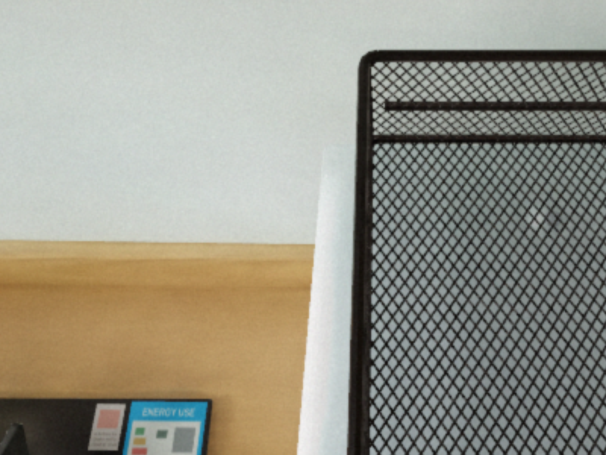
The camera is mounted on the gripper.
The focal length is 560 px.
More than 30 centimetres between the camera and pixel <434, 331>? Answer: No.
Please report the distance between the lens and pixel <362, 117>. Reply in plain English. Answer: Somewhere near 15.4 centimetres.
Of pixel <481, 422> and pixel <46, 428>, which sits deeper in the scene? Reply in plain English. Answer: Pixel <46, 428> lies farther out.
what depth is pixel <429, 93> at
Reply in plain English. Answer: About 17.6 centimetres from the camera.
